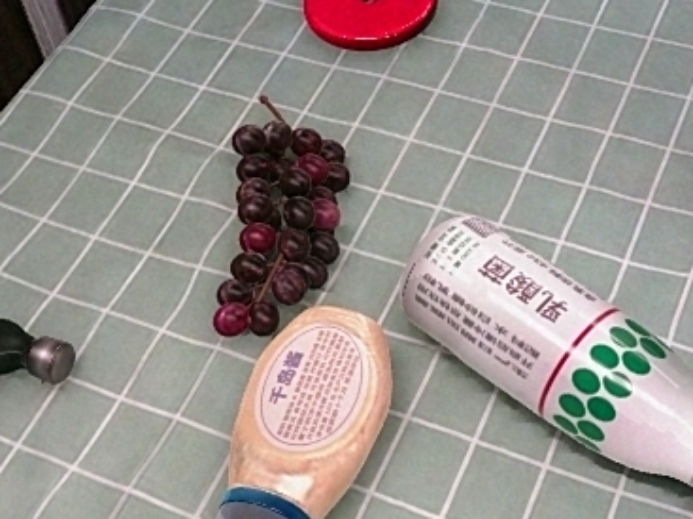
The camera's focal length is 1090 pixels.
Input: From the camera's point of view, how much farther is the dark red grapes at (297,178) than the white bottle at (482,267)? I need it in millimetres.
Output: 89 millimetres
Input: Answer this for the image: the spot at (199,117) closer to the camera than the beige sauce bottle at (297,440)? Reply YES or NO.
Output: NO
Input: dist the spot at (259,91) to the beige sauce bottle at (297,440)? I need it in millimetres.
Output: 303 millimetres
Input: Could you estimate how far the spot at (259,91) is from the camera? I need it in millimetres.
Output: 753 millimetres
Input: For this image, determine the depth of the spot at (675,452). I need it in millimetres.
Output: 508 millimetres
Input: Give the depth of the spot at (637,423) relative to the camera. I need it in millimetres.
Output: 510 millimetres
